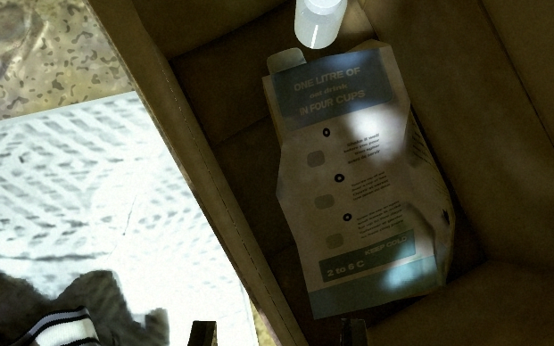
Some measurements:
### Please compute the straight-line distance between the translucent white bottle at x=306, y=23 and the spot at pixel x=512, y=221. [cm]
~18.6 centimeters.

### camera to the translucent white bottle at x=306, y=23 distance pls
[cm]
~44.8 centimeters.

### What is the distance between the spot at pixel x=73, y=307 and the spot at pixel x=147, y=27, measured point to point? [cm]
~22.3 centimeters.

### In the actual world, the spot at pixel x=45, y=328 is how far from the spot at pixel x=367, y=22? [cm]
~31.9 centimeters.

### Can you tell how far the spot at pixel x=512, y=221 is from the camera? [cm]
~42.0 centimeters.

### Where along the depth axis is the spot at pixel x=463, y=161, counting from the camera? [cm]
~45.9 centimeters.

